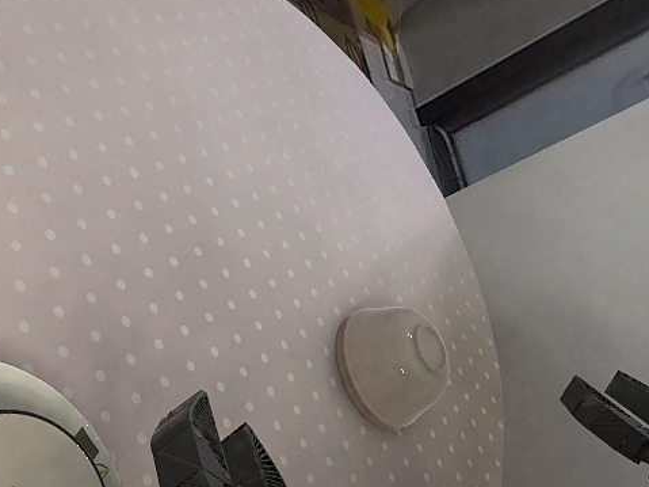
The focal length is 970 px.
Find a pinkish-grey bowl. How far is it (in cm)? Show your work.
Location: (401, 360)
Edges: (370, 309), (422, 413)
Size in the image = sqrt((422 - 370)^2 + (413 - 309)^2) = 116 px
Actual size: about 11.4 cm
Depth = focal length * actual size / size in the image = 970 * 11.4 / 116 = 95.3 cm
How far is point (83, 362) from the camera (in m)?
0.705
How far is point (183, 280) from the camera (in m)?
0.822
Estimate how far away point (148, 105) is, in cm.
87.4
